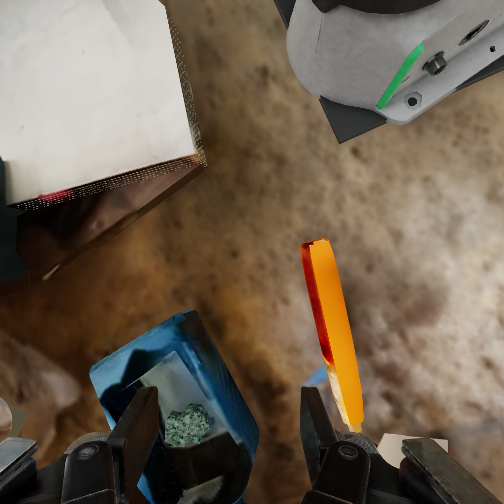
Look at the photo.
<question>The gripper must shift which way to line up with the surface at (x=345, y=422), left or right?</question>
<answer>Right.</answer>
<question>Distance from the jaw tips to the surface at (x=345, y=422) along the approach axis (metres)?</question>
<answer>Approx. 0.143 m.</answer>
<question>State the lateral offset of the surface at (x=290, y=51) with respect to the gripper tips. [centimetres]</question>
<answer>4.6 cm right.</answer>
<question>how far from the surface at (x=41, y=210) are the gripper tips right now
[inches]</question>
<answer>Approx. 11.9 in.</answer>
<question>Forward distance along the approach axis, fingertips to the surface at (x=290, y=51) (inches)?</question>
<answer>Approx. 7.7 in.</answer>
